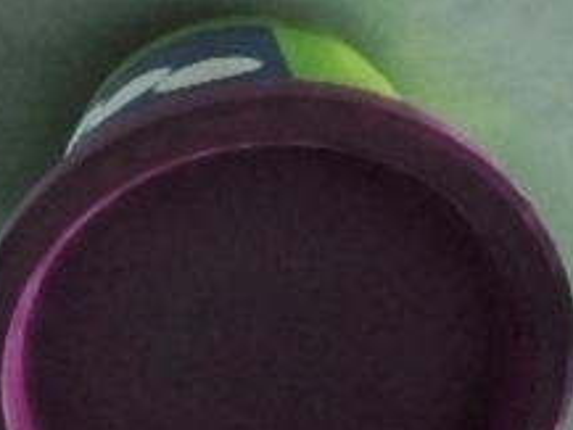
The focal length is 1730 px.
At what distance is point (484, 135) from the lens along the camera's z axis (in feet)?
0.627

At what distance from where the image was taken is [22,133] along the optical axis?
0.619 ft

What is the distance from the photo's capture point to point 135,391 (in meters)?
0.147

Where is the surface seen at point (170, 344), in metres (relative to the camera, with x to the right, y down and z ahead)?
(-0.010, 0.011, 0.146)

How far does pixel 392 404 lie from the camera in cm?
14.9

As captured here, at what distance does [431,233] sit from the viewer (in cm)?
14.3

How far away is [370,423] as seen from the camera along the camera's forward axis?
0.489 ft

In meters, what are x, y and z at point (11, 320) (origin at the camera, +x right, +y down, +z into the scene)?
(-0.022, 0.009, 0.139)

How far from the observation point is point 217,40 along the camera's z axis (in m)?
0.170

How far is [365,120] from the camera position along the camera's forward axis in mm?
134

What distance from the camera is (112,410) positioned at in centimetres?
14.8
